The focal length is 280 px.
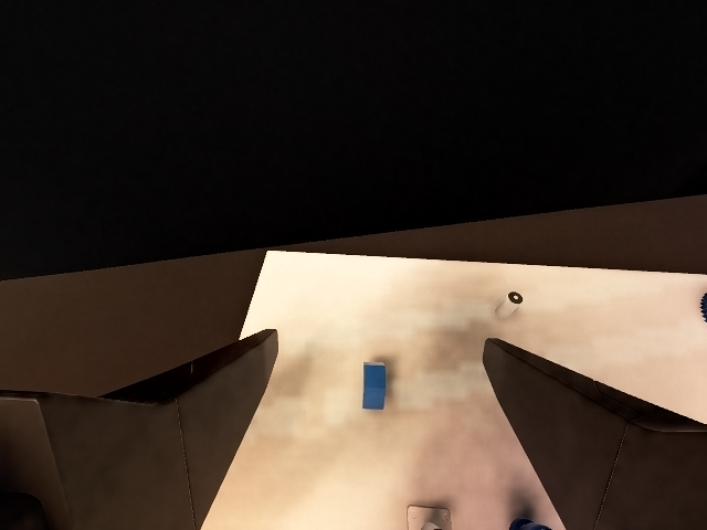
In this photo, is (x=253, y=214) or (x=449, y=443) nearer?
(x=449, y=443)

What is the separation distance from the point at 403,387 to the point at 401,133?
513 mm

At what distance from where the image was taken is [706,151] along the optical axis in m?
0.749

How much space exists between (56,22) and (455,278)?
546 millimetres

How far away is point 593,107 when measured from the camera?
0.578 metres

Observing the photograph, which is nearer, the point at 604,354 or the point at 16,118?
the point at 604,354

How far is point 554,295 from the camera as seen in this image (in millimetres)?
178

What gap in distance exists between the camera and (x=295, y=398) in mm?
143

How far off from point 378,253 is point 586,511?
0.160m

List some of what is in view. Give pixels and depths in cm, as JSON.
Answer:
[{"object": "small blue block", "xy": [377, 393], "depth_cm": 12.3}]

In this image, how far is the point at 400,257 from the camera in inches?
8.01

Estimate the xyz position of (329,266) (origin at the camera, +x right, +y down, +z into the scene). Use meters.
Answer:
(-0.016, 0.001, 0.191)

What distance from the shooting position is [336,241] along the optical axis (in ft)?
0.698

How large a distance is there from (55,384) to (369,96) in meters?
0.514

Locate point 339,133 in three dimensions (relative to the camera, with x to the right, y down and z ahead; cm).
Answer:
(-2.5, -24.2, 51.8)

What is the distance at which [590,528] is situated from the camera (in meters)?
0.061

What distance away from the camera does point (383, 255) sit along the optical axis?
20.5cm

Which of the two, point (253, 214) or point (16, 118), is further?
point (253, 214)
